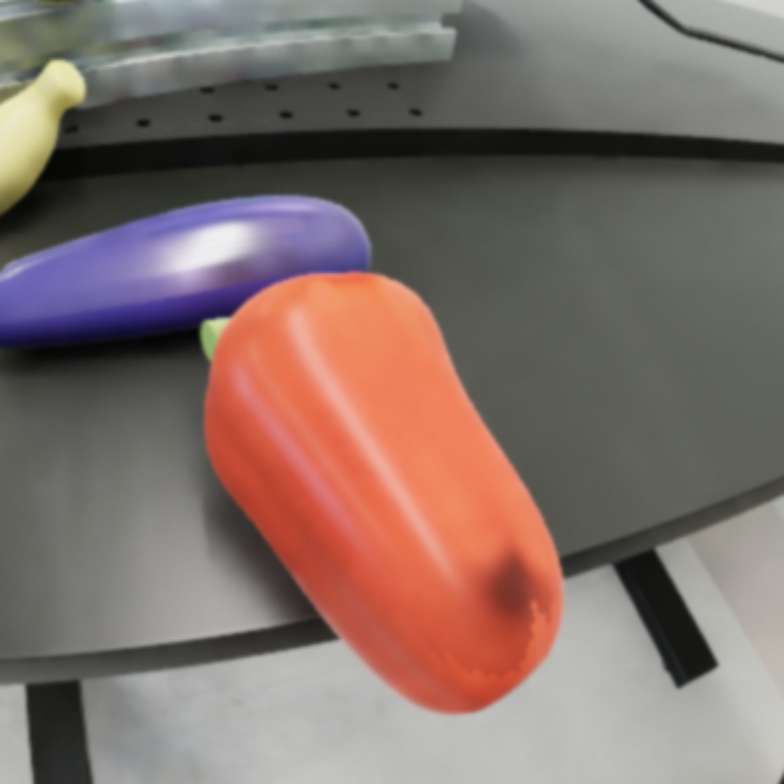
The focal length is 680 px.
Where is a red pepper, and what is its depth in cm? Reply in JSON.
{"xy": [423, 529], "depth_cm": 8.3}
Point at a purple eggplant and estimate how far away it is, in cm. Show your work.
Location: (136, 300)
Edge pixels: (155, 215), (183, 330)
Span in pixels = √((183 - 155)² + (330 - 215)²) = 118 px
True span ≈ 2.8 cm
Distance from the camera = focal length · true span / span in pixels = 680 · 2.8 / 118 = 16.1 cm
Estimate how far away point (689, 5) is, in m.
0.618
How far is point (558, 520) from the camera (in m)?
0.136
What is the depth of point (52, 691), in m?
0.655
